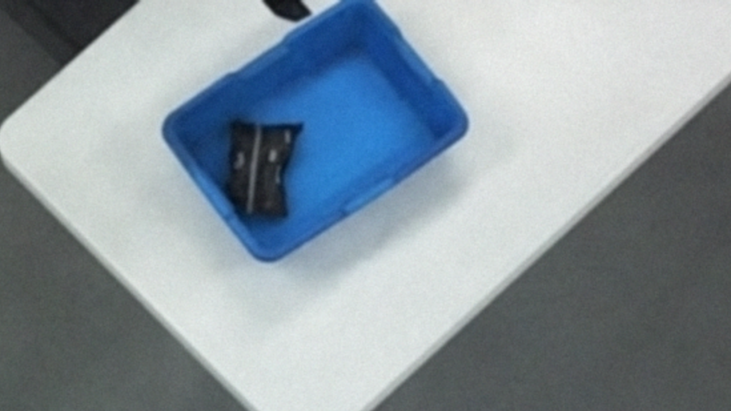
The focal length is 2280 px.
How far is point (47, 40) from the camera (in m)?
3.60
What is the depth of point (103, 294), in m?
3.65
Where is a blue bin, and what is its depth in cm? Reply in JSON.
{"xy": [382, 81], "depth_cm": 288.9}
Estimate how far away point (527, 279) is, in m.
3.61
